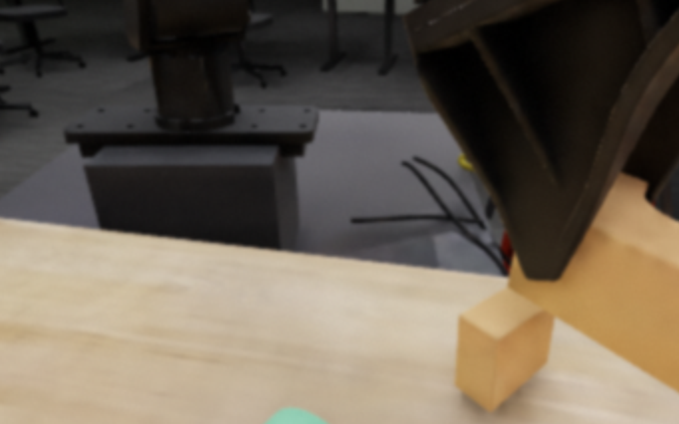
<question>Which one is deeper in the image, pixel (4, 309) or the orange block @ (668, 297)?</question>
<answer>pixel (4, 309)</answer>
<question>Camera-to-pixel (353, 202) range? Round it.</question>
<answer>65 cm</answer>
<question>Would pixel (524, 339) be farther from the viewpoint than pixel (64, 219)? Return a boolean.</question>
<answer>false</answer>
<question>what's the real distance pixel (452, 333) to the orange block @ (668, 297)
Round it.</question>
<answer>12 cm</answer>
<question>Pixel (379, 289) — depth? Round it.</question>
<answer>27 cm</answer>
